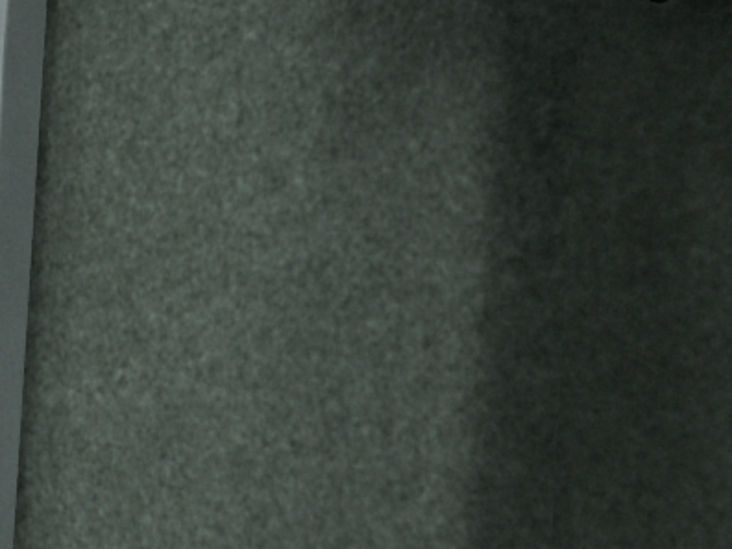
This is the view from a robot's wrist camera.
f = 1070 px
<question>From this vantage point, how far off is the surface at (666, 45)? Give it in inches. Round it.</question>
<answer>Around 31 inches</answer>
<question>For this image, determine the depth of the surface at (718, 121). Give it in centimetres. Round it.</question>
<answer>Around 77 centimetres</answer>
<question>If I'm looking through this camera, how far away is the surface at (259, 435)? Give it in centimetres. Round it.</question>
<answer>Around 88 centimetres</answer>
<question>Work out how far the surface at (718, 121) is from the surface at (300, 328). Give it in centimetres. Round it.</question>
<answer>Around 35 centimetres</answer>
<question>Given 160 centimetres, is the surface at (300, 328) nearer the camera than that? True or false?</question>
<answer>True</answer>
